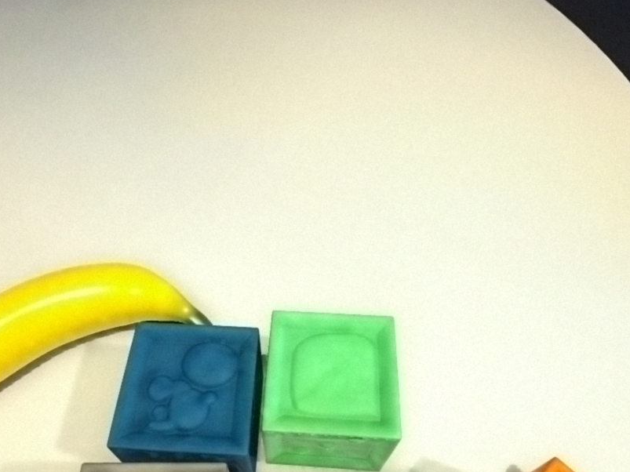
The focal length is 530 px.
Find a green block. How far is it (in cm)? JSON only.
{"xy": [312, 422], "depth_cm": 21.0}
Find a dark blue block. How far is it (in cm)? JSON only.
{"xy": [190, 384], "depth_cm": 22.0}
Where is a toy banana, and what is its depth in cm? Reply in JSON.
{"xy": [56, 323], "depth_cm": 26.2}
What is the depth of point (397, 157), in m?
0.369
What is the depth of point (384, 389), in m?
0.218
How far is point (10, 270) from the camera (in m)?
0.314
